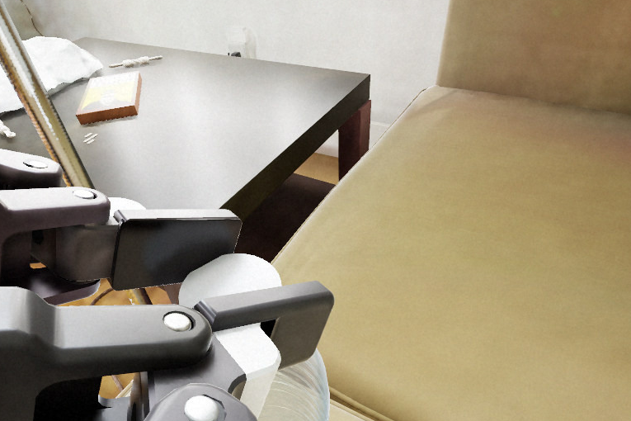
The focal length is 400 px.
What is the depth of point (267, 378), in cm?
7.2
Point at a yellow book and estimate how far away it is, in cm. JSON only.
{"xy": [104, 101], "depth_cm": 75.5}
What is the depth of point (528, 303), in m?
0.358
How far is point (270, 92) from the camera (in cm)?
76.5
